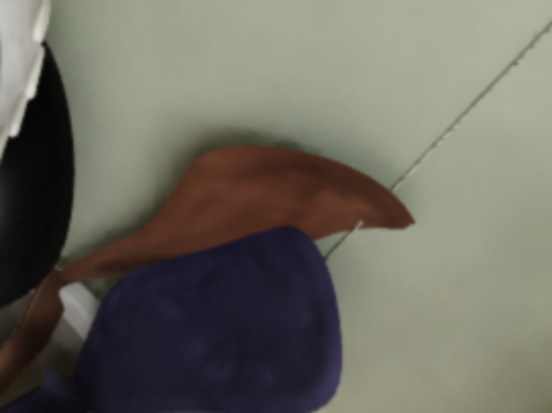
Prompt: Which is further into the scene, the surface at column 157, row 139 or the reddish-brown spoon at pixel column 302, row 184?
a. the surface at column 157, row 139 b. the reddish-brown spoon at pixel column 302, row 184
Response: a

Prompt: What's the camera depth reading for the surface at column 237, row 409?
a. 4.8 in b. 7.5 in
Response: b

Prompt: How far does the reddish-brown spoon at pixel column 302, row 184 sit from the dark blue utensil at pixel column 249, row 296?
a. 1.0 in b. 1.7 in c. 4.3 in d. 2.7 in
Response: b

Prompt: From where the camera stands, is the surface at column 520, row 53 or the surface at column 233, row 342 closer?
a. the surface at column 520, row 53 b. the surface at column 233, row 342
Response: a

